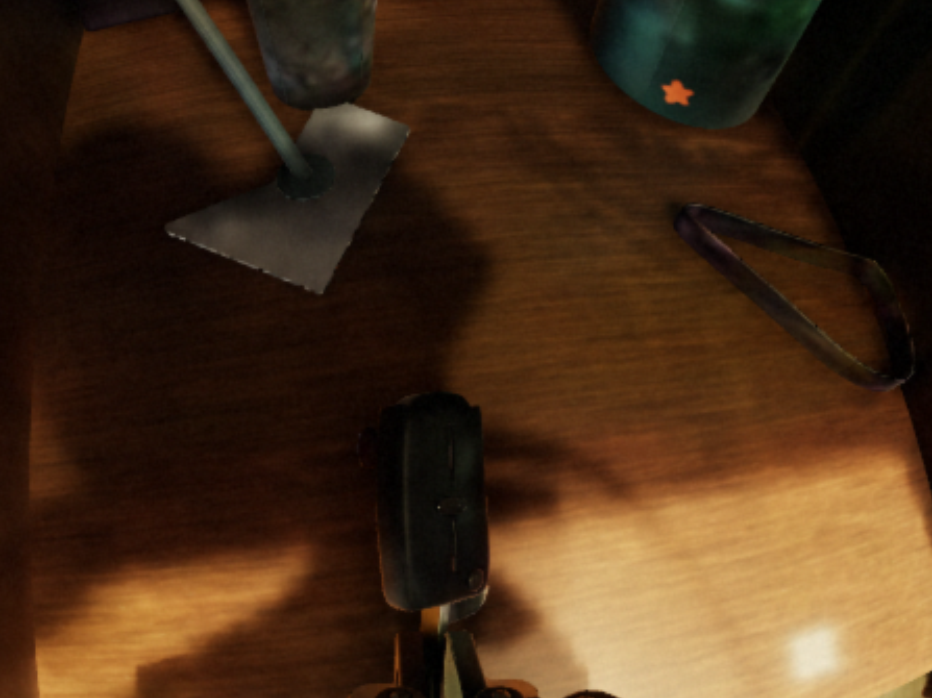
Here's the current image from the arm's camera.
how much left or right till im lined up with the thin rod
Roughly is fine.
left: 4 cm
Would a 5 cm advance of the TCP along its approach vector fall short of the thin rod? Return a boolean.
true
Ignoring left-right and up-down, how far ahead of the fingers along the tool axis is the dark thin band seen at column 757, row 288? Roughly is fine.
roughly 5 cm
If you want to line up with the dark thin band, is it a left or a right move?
right
